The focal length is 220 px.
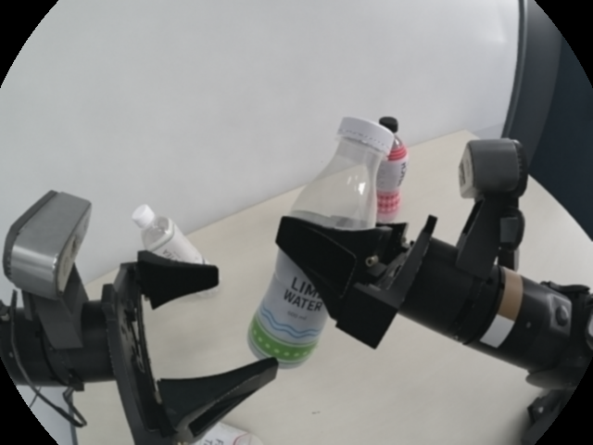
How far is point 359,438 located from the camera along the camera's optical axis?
7.91 inches

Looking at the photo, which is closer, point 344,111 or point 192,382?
point 192,382

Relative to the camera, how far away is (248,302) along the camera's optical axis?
1.261ft

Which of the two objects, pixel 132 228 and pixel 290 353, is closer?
pixel 290 353

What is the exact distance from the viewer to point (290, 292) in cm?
16.3

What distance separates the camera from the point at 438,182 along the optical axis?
480mm

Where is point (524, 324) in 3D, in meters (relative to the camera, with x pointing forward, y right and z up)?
(0.068, 0.126, -0.056)

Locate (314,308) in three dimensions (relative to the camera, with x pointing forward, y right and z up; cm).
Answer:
(16.2, 1.4, -6.5)

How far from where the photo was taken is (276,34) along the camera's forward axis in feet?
0.997

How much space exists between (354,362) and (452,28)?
0.825m

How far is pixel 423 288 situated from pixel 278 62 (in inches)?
16.67

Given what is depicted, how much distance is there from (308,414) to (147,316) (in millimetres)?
388

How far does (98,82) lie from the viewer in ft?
0.760

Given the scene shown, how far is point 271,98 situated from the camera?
39.2cm

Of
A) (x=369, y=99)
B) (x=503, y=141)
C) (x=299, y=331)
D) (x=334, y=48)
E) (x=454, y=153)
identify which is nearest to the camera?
(x=503, y=141)

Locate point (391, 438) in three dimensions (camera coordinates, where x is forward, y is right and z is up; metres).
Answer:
(0.188, 0.133, -0.302)

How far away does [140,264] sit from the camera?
0.481 feet

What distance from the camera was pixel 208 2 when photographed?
0.727 ft

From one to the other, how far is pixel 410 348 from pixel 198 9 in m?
0.640

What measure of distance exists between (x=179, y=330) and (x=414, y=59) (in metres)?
0.814

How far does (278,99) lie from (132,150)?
1.027ft

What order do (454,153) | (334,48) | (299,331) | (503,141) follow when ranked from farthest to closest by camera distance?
(454,153) → (334,48) → (299,331) → (503,141)
